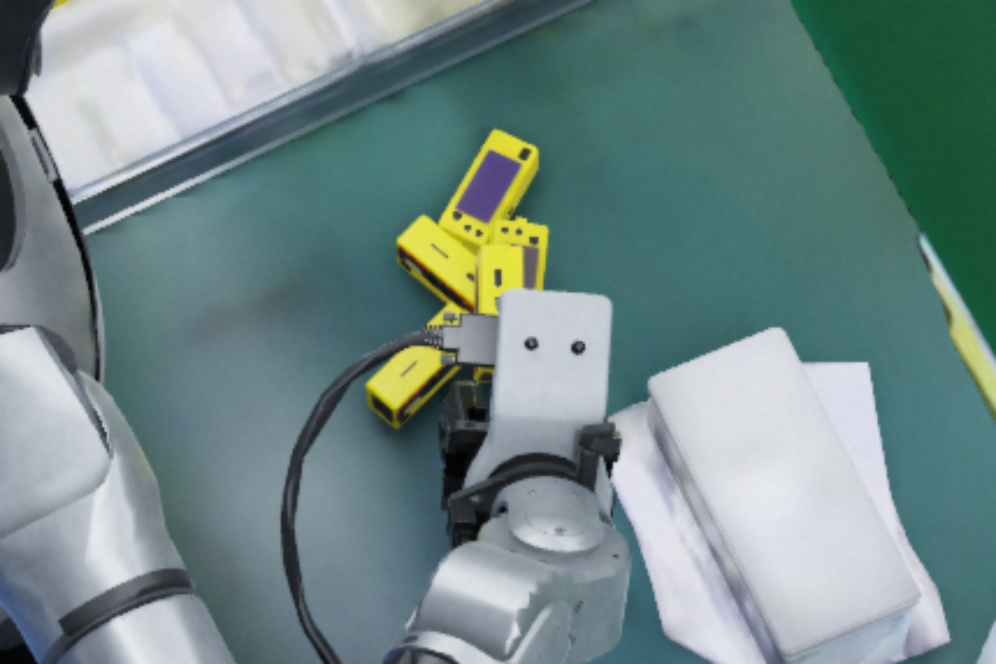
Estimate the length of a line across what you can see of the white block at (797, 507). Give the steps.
True span ≈ 12.2 cm
Endpoints: (645, 560), (886, 477)
Span in the image = sqrt((886 - 645)^2 + (560 - 477)^2) = 255 px
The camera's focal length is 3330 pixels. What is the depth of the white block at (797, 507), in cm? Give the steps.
Distance = focal length * true span / span in the image = 3330 * 12.2 / 255 = 159.3 cm
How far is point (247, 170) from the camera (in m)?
1.66
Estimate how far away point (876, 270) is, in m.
1.62
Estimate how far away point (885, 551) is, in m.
1.50
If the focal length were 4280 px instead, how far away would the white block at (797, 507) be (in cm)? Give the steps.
Distance = focal length * true span / span in the image = 4280 * 12.2 / 255 = 204.8 cm
